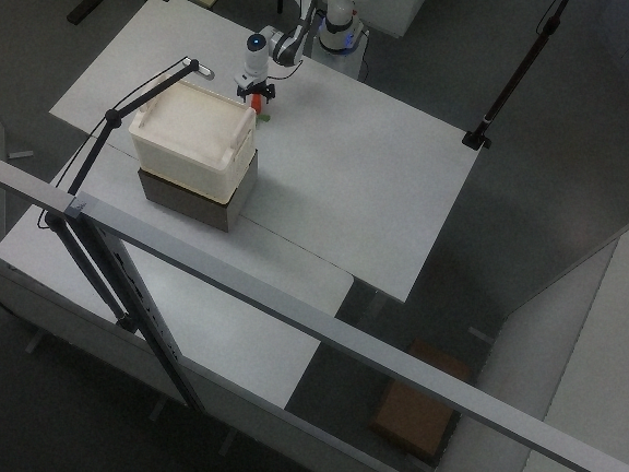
From the lens, the cream container at (192, 139) is about 1.91 metres away.
Of the dark brown box at (205, 207) and the surface at (368, 322), the one farther from the camera is the surface at (368, 322).
Relative to the camera, the surface at (550, 111) sits at a depth of 3.59 metres.
In this image, the depth of the surface at (246, 63) is roughly 2.20 metres.
In camera coordinates, the surface at (197, 98) has a depth of 1.98 metres.
Comparing the surface at (518, 114) and the surface at (245, 102), the more distant object is the surface at (518, 114).
The surface at (521, 205) sits 3.31 metres from the camera.
